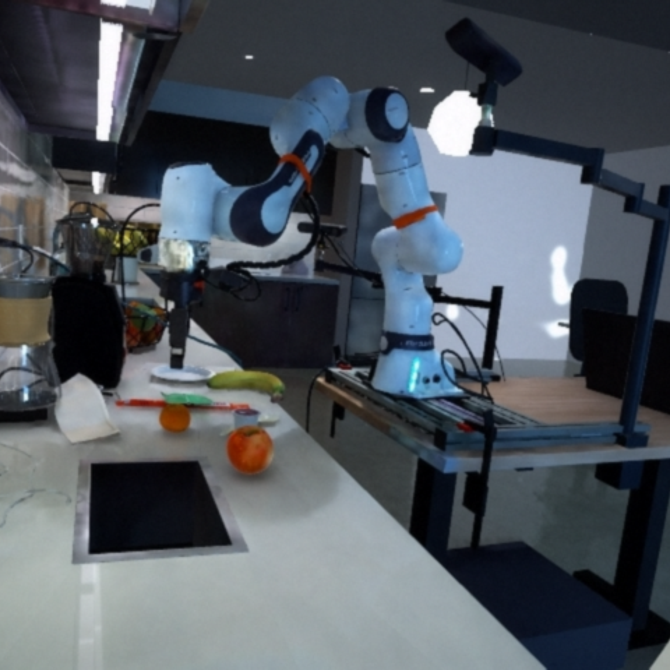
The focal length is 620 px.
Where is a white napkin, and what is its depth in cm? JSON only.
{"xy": [73, 413], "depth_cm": 104.1}
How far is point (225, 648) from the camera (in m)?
0.514
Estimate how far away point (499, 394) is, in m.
1.707
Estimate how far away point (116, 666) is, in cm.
48.3
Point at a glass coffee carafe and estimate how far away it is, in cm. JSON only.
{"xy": [4, 383], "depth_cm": 99.2}
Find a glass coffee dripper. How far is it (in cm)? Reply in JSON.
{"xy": [28, 318], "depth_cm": 100.3}
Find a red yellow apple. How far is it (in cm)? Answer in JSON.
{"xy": [253, 444], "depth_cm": 86.7}
